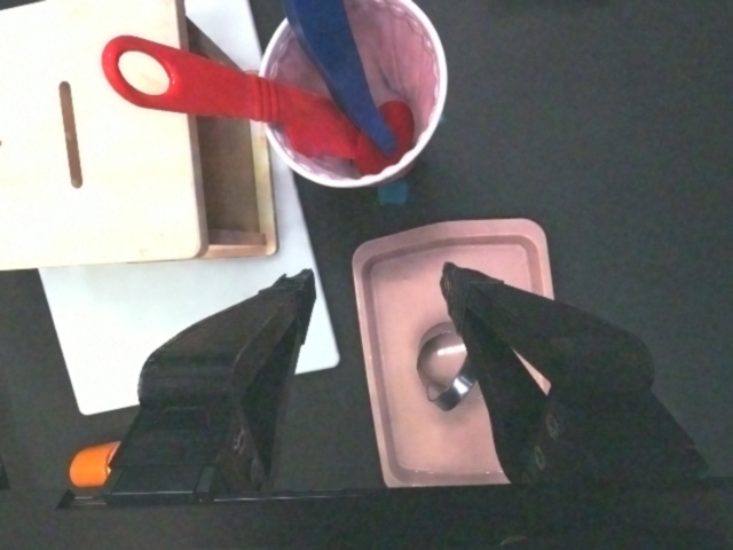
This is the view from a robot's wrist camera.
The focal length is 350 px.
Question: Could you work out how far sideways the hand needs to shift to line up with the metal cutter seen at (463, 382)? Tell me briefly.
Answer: About 5.6 cm to the right, I think.

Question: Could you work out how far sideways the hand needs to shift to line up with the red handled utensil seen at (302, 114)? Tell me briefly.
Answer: About 3.8 cm to the left, I think.

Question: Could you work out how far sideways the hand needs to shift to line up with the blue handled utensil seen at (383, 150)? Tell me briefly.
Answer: About 1.2 cm to the right, I think.

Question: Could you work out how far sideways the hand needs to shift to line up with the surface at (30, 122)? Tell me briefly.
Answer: About 19.8 cm to the left, I think.

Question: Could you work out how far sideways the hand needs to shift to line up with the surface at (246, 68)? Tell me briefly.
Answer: About 9.7 cm to the left, I think.

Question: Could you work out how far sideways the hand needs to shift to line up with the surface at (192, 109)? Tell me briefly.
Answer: About 7.9 cm to the left, I think.

